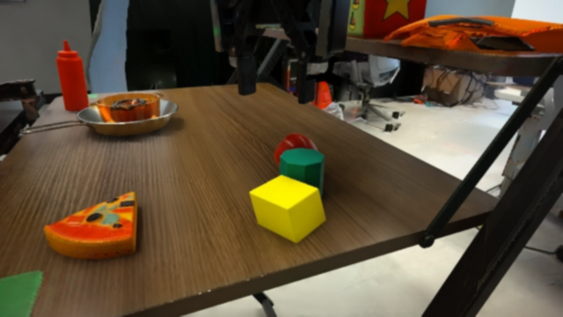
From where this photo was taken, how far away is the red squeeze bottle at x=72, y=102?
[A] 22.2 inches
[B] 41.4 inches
[A] 22.2 inches
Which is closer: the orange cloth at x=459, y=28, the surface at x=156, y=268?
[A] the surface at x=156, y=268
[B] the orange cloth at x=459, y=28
[A] the surface at x=156, y=268
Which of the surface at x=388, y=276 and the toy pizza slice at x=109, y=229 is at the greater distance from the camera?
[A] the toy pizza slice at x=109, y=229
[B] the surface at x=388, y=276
[B] the surface at x=388, y=276
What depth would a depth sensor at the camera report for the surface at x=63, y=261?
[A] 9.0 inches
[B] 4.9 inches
[A] 9.0 inches
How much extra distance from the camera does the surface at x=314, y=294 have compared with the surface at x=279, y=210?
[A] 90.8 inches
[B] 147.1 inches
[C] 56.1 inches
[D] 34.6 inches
[D] 34.6 inches
